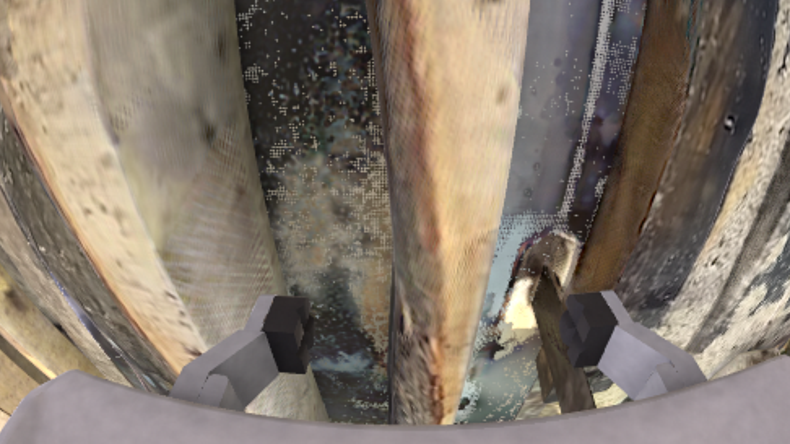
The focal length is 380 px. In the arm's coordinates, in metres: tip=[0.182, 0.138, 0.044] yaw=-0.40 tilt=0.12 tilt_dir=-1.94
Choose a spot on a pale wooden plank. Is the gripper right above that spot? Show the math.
Pale wooden plank: at (457, 75)
Going straight down, the gripper lands at: (435, 241)
Offset right in the image ≈ 0.004 m
Offset up in the image ≈ 0.062 m
Image right, in the arm's axes = (cos(yaw), sin(yaw)) = (cos(-0.40), sin(-0.40)) = (0.921, -0.389)
Image up, in the arm's axes = (-sin(yaw), cos(yaw)) = (0.389, 0.921)
Move = offset right · image right + offset up · image up = 0.004 · (0.921, -0.389) + 0.062 · (0.389, 0.921) = (0.028, 0.056) m
Target = tip + move = (0.182, 0.138) + (0.028, 0.056) = (0.210, 0.194) m
Distance to move = √(0.028² + 0.056²) = 0.063 m
Lined up (within 0.02 m)? 0.063 ≥ 0.02, so no
